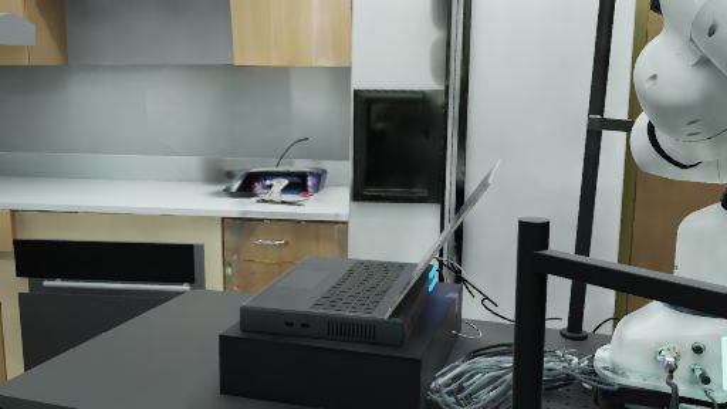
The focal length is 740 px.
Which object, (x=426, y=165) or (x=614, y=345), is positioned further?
(x=426, y=165)

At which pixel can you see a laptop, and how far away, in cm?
(340,294), 113.9 cm

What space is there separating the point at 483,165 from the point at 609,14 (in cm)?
104.8

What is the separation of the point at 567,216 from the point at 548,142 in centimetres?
23.7

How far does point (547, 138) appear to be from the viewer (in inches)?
88.70

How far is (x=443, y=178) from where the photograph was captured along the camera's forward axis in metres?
2.298

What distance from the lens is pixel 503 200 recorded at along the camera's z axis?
2302 millimetres

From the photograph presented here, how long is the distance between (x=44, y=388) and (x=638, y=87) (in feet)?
3.015

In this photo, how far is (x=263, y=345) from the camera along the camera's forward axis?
1.058m

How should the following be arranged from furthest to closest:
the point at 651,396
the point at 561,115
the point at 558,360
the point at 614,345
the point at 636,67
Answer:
the point at 561,115, the point at 558,360, the point at 614,345, the point at 651,396, the point at 636,67

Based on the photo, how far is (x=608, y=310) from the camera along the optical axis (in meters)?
2.316

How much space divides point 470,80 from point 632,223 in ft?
2.381

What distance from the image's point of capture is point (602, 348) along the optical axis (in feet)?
3.748

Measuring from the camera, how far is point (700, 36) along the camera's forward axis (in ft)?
2.352

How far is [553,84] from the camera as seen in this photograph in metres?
2.225

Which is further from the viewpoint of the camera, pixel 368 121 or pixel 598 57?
pixel 368 121

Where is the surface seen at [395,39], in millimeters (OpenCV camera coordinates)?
(98, -506, 2262)

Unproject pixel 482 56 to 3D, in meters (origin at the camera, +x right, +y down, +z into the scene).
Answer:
(0.359, -0.449, 2.237)
